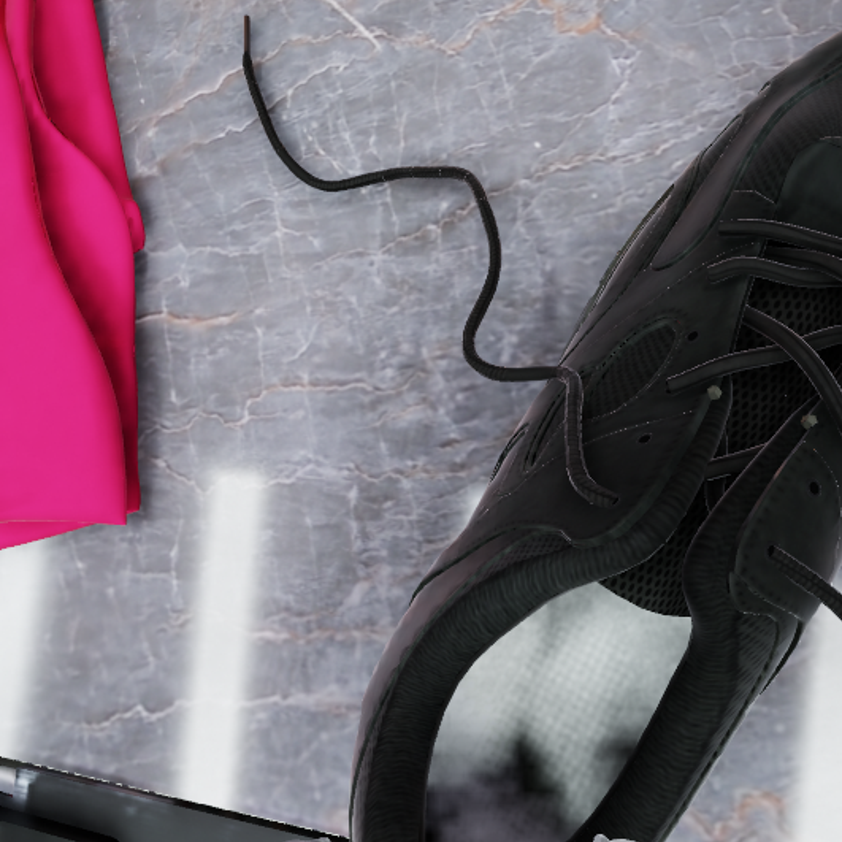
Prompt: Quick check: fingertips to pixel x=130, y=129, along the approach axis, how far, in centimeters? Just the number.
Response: 26.3

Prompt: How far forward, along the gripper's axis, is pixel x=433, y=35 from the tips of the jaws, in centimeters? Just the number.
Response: 24.4

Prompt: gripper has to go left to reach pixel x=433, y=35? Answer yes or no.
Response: Yes

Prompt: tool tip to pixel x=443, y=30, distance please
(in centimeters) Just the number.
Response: 28.2

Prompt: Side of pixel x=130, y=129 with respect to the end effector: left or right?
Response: left

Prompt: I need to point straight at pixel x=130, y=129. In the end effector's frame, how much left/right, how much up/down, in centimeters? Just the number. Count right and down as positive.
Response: [-14.9, -10.8]

